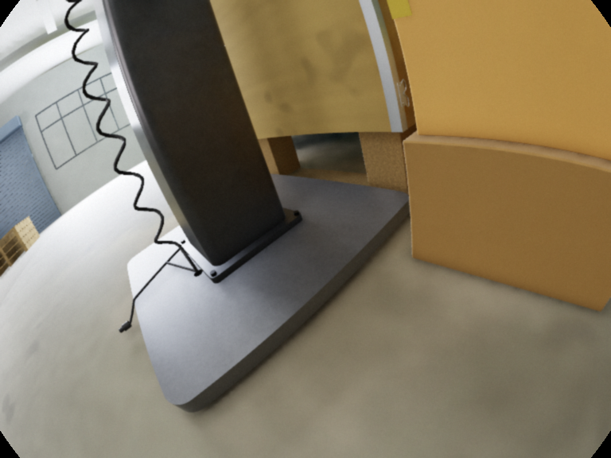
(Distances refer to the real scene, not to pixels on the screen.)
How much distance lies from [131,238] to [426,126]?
0.95 m

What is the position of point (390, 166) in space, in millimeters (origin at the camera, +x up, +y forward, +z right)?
(115, 439, 157)

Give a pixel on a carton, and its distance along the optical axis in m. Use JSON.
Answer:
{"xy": [527, 238], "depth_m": 0.198}

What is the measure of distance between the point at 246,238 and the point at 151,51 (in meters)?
0.32

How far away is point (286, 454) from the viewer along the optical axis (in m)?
0.17

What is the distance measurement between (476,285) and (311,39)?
1.551 feet

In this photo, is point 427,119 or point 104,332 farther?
point 104,332

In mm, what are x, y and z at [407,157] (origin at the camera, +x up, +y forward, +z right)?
(80, 262, 115)

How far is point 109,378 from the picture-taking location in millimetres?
274

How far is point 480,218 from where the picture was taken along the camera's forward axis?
233 millimetres

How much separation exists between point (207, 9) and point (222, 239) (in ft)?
1.18

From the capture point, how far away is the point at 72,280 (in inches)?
25.77

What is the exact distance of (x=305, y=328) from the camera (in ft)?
0.97

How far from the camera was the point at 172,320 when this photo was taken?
1.045 feet

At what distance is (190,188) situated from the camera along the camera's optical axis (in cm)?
32.1

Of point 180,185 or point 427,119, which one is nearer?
point 427,119

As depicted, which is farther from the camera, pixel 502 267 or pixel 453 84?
pixel 502 267

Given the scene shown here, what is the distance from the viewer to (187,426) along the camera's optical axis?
0.20 meters
